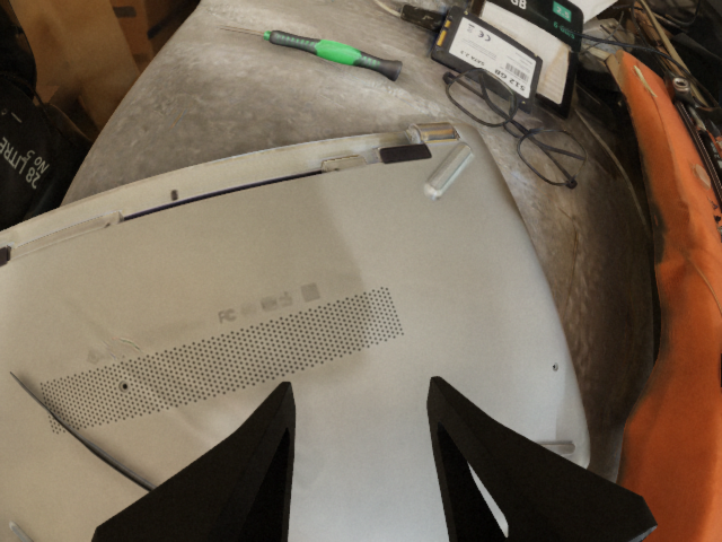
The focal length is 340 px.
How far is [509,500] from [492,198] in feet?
0.55

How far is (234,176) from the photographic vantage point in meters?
0.16

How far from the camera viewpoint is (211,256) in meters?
0.13

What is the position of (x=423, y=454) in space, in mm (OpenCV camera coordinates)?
(28, 81, 135)

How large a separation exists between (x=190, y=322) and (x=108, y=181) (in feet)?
0.32

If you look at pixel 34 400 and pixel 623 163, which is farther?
pixel 623 163

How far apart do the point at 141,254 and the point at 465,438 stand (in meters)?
0.14

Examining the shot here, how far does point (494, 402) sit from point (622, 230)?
222mm

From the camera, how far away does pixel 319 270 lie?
0.14 metres

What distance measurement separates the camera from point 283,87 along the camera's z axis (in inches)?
7.40

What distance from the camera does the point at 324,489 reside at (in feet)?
0.40

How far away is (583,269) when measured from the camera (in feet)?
0.71

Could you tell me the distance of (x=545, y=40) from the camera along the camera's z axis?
24.7 cm

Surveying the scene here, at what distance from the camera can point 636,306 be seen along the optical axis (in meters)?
0.23

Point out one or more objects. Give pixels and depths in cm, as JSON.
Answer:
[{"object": "black box", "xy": [581, 95], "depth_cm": 28.5}, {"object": "dark cable connector", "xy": [421, 18], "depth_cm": 24.1}, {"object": "dark framed eyeglasses", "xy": [548, 156], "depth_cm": 22.7}]

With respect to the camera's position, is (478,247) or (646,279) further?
(646,279)

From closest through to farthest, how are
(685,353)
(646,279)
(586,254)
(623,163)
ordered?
(685,353) → (586,254) → (646,279) → (623,163)

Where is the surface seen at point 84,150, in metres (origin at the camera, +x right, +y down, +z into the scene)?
(-0.489, -0.212, 0.440)
